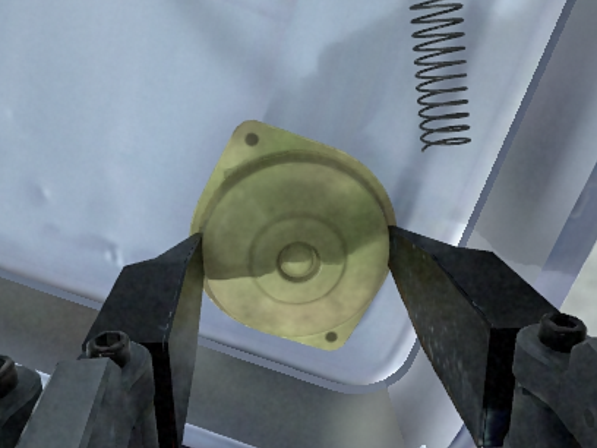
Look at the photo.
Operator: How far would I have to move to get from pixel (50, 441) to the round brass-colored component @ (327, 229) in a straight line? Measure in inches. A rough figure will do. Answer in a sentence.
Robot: The Euclidean distance from pixel (50, 441) to the round brass-colored component @ (327, 229) measures 3 inches.
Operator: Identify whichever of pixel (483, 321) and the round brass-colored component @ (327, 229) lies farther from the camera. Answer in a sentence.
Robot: Of pixel (483, 321) and the round brass-colored component @ (327, 229), the more remote from the camera is the round brass-colored component @ (327, 229).
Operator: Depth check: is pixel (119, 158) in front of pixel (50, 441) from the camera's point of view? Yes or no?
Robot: no
